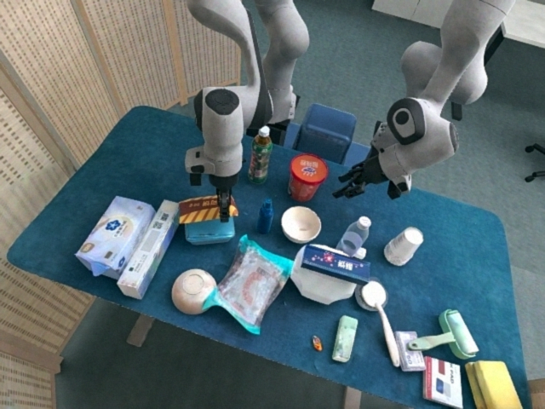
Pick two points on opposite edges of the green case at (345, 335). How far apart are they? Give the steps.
Physical size ≈ 10.9 cm
Edge pixels: (340, 361), (349, 316)
Apparent size = √((349 − 340)² + (361 − 316)²) = 46 px
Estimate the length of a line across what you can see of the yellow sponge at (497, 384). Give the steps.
Physical size ≈ 7.4 cm
Edge pixels: (482, 391), (511, 380)
Apparent size = √((511 − 482)² + (391 − 380)²) = 31 px
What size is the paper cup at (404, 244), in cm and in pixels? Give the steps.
Physical size ≈ 10.2 cm
Edge pixels: (394, 255), (419, 230)
Apparent size = √((419 − 394)² + (255 − 230)²) = 35 px
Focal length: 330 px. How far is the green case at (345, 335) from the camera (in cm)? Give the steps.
Depth = focal length × physical size ÷ apparent size = 330 × 10.9 ÷ 46 = 78.2 cm
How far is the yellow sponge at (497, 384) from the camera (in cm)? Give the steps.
Depth = focal length × physical size ÷ apparent size = 330 × 7.4 ÷ 31 = 78.8 cm
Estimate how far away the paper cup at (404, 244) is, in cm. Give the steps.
Depth = focal length × physical size ÷ apparent size = 330 × 10.2 ÷ 35 = 96.2 cm
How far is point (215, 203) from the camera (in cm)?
89.4
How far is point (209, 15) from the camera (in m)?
0.69
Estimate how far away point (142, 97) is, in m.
2.08
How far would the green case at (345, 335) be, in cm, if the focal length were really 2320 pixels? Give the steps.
Depth = focal length × physical size ÷ apparent size = 2320 × 10.9 ÷ 46 = 549.7 cm
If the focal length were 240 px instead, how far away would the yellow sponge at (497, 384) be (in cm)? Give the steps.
Depth = focal length × physical size ÷ apparent size = 240 × 7.4 ÷ 31 = 57.3 cm
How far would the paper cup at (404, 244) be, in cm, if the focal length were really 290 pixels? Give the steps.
Depth = focal length × physical size ÷ apparent size = 290 × 10.2 ÷ 35 = 84.5 cm
